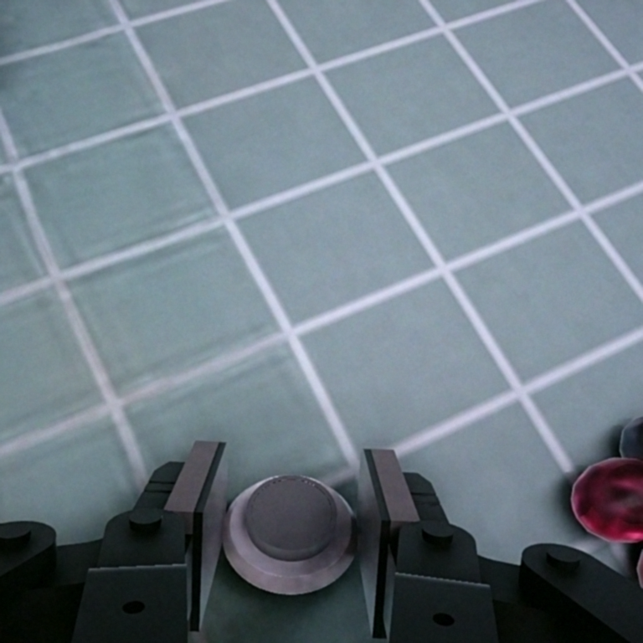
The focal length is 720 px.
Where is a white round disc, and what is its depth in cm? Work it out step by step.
Position in the image: (308, 545)
Edges: (289, 474), (289, 594)
Size in the image = 594 - 474 = 120 px
Real size ≈ 2.5 cm
Distance = focal length * real size / size in the image = 720 * 2.5 / 120 = 15.0 cm
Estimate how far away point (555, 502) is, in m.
0.171
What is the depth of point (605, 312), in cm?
19.4
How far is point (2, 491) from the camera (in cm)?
16.3
